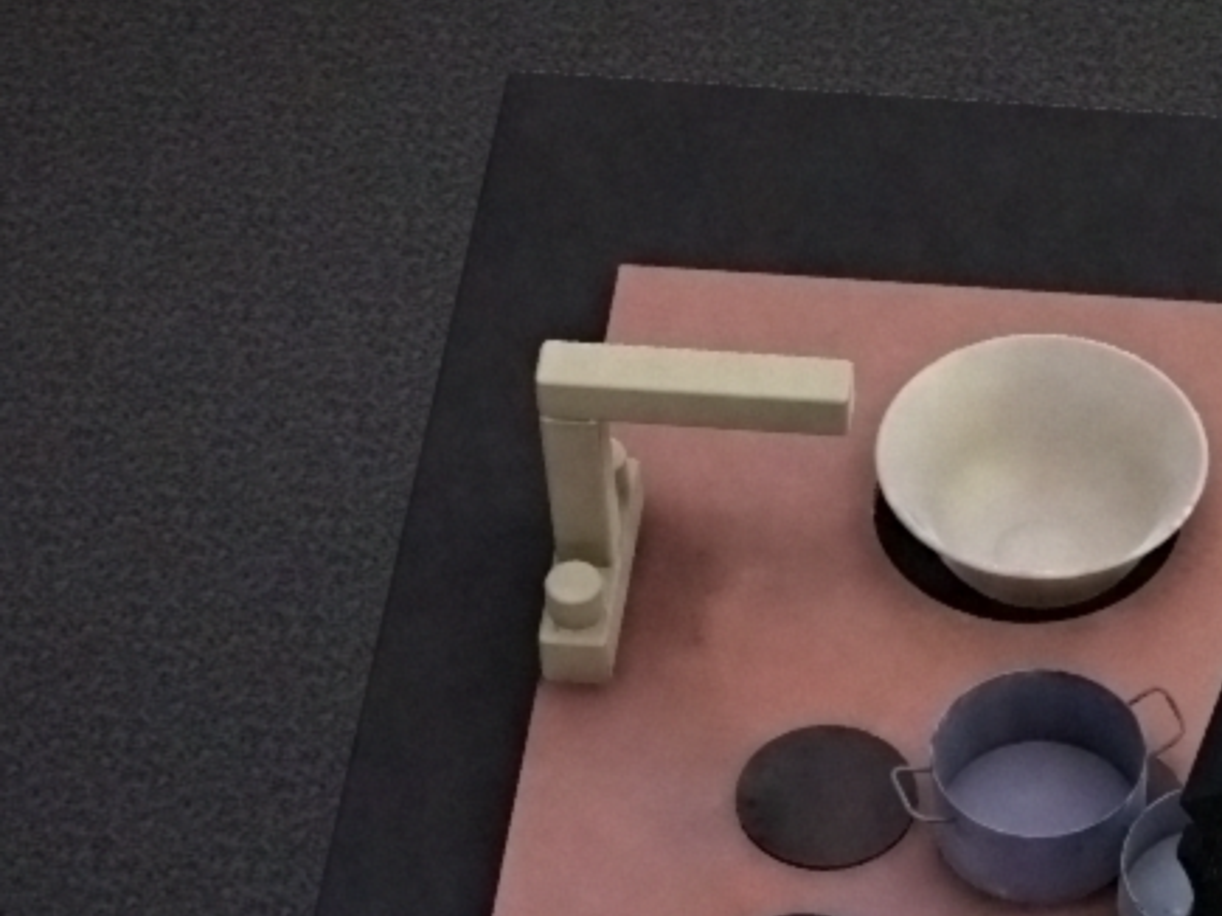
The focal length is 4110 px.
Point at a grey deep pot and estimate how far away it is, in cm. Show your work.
Position in the image: (1040, 796)
Endpoints: (975, 887), (1075, 672)
Span in pixels = √((1075 − 975)² + (887 − 672)²) = 237 px
Real span ≈ 12.8 cm
Distance = focal length × real span / span in pixels = 4110 × 12.8 / 237 = 222.0 cm
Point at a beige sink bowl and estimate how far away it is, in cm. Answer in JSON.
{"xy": [964, 473], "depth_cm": 236.2}
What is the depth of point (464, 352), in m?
2.456
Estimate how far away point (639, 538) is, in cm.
231.6
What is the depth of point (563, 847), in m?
2.187
